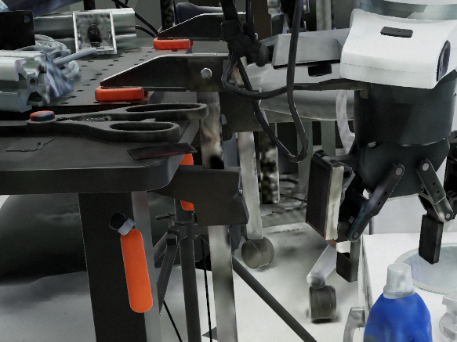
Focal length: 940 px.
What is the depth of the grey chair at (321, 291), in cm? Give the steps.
Physical span ≈ 14.2 cm
Edge pixels: (321, 254), (321, 318)
Span in the image = 318 − 254 = 64 px
Depth = focal length × physical span / span in the image = 940 × 14.2 / 64 = 208.6 cm
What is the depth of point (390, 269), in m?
0.752
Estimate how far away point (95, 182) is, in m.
0.594
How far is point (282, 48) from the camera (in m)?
0.708
